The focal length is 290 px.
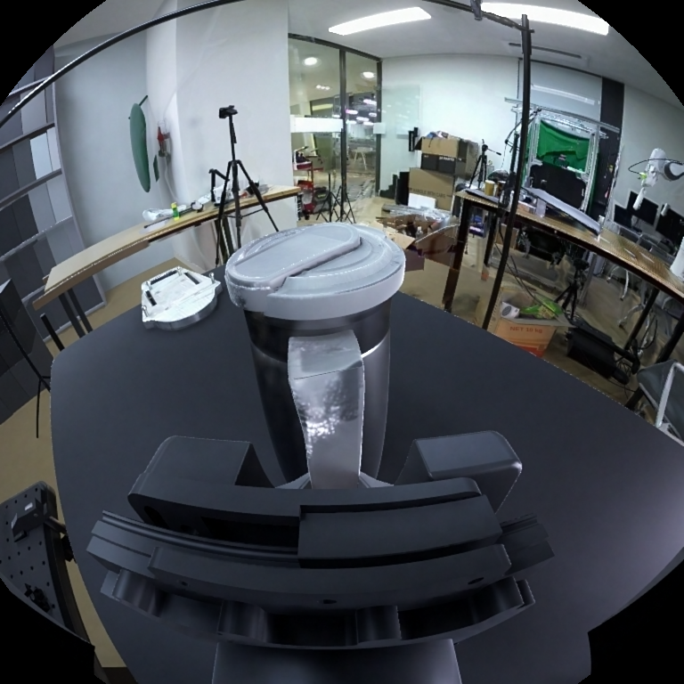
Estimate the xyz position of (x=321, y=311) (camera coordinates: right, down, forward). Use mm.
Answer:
(-7, -11, 104)

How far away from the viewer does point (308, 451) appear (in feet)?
0.35

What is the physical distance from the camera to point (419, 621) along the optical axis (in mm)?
28

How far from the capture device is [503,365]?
0.40 metres

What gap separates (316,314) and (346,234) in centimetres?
5.2

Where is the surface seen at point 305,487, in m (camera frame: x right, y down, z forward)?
(-0.015, 0.059, 0.105)

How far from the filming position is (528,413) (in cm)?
32.4

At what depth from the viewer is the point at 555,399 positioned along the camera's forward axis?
1.107 ft

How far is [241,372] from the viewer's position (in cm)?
39.4

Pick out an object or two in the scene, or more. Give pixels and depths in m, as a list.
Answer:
- light grey lid (273,275): 0.102 m

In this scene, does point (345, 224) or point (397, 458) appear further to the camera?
point (397, 458)

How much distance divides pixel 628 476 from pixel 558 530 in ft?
0.53

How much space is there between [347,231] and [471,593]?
14.3cm

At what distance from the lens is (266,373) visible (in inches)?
5.58

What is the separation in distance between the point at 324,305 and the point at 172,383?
14.78 inches

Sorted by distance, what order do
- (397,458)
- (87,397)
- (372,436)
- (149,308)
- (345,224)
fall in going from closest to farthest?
1. (345,224)
2. (372,436)
3. (397,458)
4. (87,397)
5. (149,308)

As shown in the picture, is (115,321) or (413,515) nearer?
(413,515)

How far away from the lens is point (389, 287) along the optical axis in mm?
113
